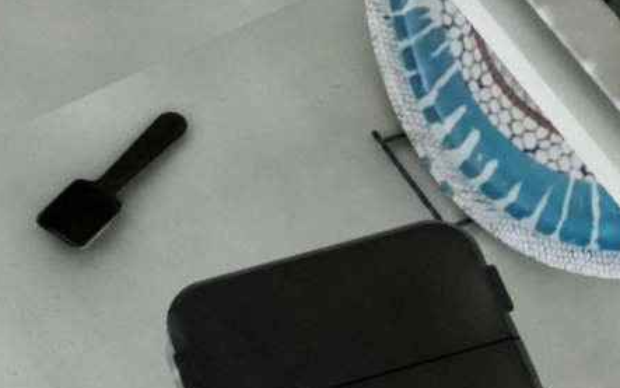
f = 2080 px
Between the black coffee scoop seen at x=79, y=210 and pixel x=507, y=373, which is further from where the shot was taken?
the black coffee scoop seen at x=79, y=210

What's the depth to the wire plate stand seen at x=416, y=188?
about 1.49m

Please tell me the depth of pixel x=97, y=185 as seen from the camera.
about 1.48m

Can you estimate how far the wire plate stand seen at x=416, y=188 is from pixel x=322, y=77?
about 0.14m

